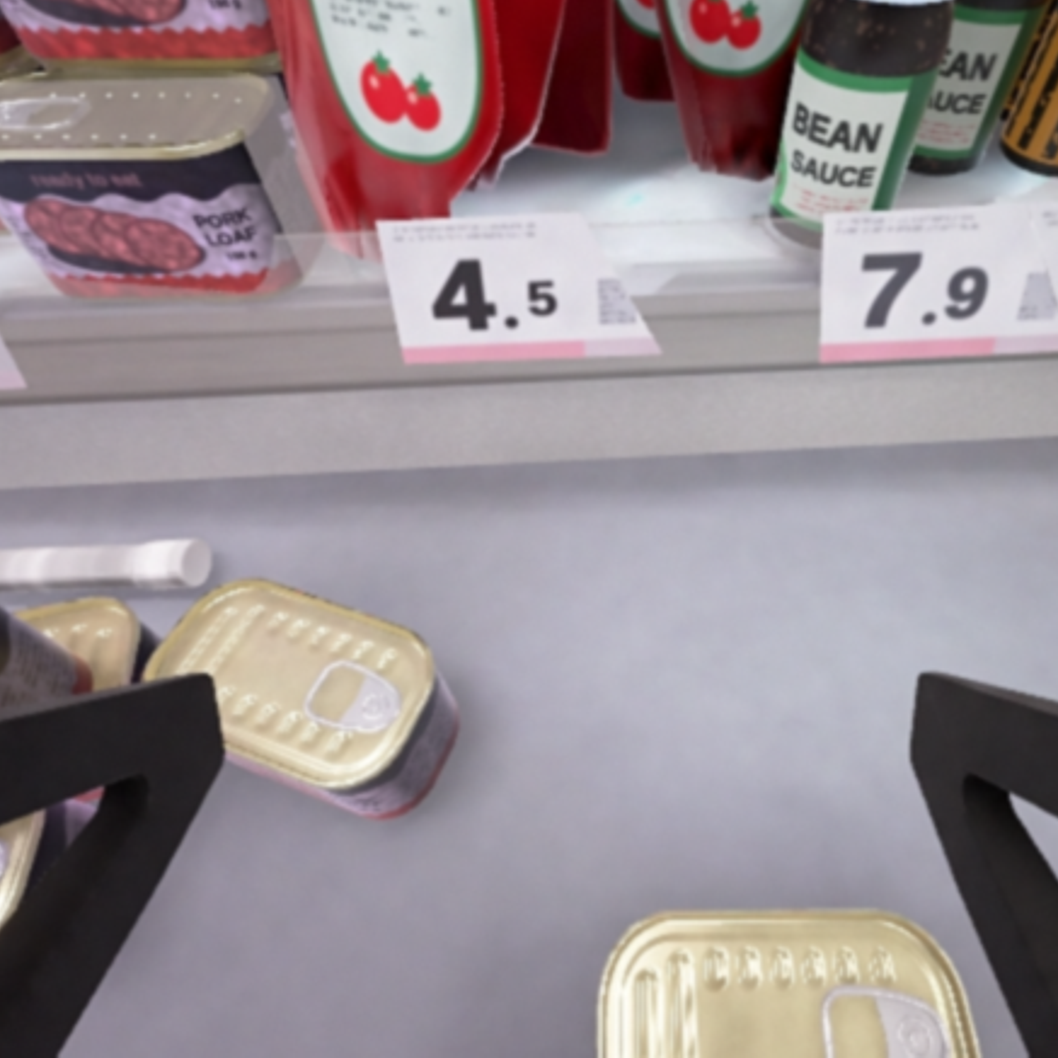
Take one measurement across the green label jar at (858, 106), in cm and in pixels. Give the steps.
Real size ≈ 4.6 cm
Edges: (789, 94), (921, 118)
Apparent size = √((921 - 789)² + (118 - 94)²) = 134 px
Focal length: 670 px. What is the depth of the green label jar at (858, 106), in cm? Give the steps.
Distance = focal length × real size / apparent size = 670 × 4.6 / 134 = 23.0 cm
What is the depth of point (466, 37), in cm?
19.8
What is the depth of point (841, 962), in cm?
18.9
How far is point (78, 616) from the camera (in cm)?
25.1
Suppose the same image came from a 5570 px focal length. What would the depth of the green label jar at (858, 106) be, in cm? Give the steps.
Distance = focal length × real size / apparent size = 5570 × 4.6 / 134 = 191.2 cm
